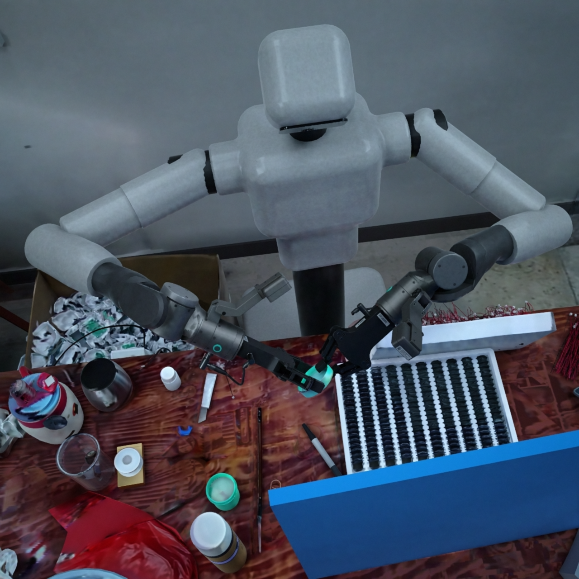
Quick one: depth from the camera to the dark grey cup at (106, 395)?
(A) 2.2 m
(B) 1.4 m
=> B
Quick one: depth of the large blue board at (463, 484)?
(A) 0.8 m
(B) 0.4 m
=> A
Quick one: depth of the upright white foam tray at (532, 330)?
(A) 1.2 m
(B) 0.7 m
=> A
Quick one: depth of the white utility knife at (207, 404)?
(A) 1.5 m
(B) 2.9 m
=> A
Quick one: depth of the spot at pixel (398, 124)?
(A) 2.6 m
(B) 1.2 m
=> B
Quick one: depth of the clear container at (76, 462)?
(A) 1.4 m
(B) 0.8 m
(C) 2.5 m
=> A
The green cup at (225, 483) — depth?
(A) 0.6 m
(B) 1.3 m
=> B
